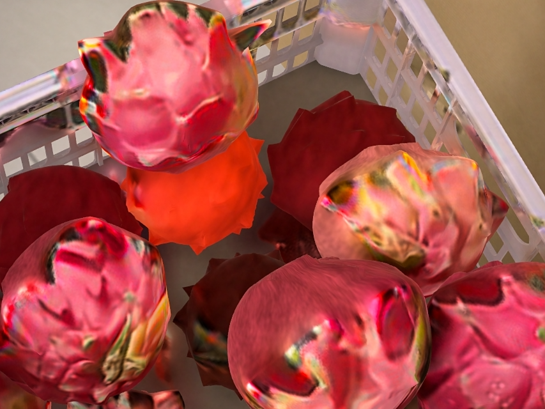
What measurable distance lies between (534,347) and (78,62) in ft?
1.013

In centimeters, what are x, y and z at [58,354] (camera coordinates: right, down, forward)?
(-11.7, 8.2, 83.2)

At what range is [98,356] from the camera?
83.2 cm

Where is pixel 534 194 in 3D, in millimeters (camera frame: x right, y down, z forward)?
(152, -6, 882)

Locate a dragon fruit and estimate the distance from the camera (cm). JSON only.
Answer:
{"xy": [273, 353], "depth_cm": 77.8}

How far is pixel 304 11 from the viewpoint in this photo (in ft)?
3.197

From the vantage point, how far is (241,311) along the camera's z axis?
2.634ft

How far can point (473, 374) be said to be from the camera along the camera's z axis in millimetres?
801

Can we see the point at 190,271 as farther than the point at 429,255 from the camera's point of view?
Yes

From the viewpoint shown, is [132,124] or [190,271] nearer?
[132,124]

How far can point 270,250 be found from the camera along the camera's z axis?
38.67 inches

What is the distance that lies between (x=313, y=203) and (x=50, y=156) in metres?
0.168

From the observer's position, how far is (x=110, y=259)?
837 millimetres

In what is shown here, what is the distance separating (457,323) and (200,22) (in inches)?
8.50

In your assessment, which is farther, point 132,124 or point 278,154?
point 278,154

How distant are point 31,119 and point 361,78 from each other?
246 millimetres

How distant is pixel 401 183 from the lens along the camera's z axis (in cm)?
86.3

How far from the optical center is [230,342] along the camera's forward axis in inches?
31.76
